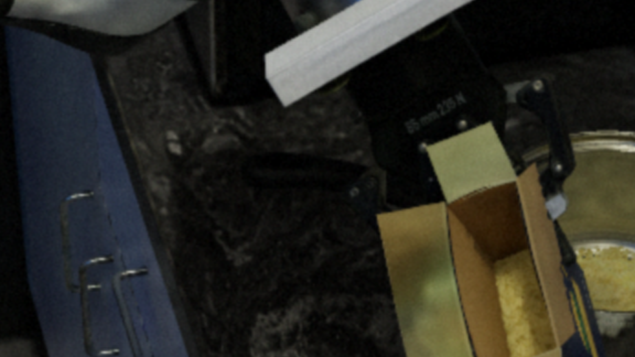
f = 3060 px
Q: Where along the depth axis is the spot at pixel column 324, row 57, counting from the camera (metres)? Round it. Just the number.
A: 1.7
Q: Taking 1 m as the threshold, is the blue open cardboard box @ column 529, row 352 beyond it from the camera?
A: Yep
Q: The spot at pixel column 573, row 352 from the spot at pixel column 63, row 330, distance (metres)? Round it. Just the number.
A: 1.3
